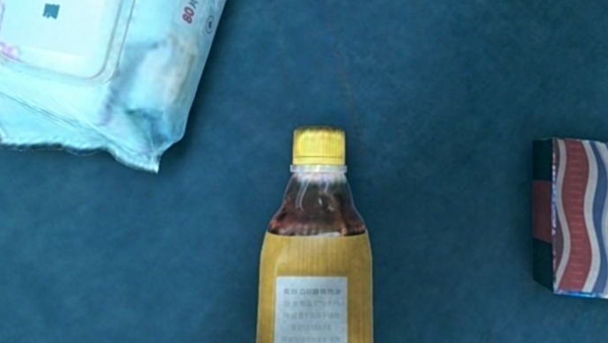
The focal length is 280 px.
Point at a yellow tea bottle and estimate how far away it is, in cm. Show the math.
Position in the image: (298, 309)
Endpoints: (258, 319), (373, 319)
Size in the image = 373 - 258 = 115 px
Actual size ~ 5.5 cm
Distance = focal length * actual size / size in the image = 280 * 5.5 / 115 = 13.4 cm
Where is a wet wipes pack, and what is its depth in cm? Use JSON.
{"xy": [69, 11], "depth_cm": 13.9}
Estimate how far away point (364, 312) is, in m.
0.13
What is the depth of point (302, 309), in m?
0.13
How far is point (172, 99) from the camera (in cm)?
16.7
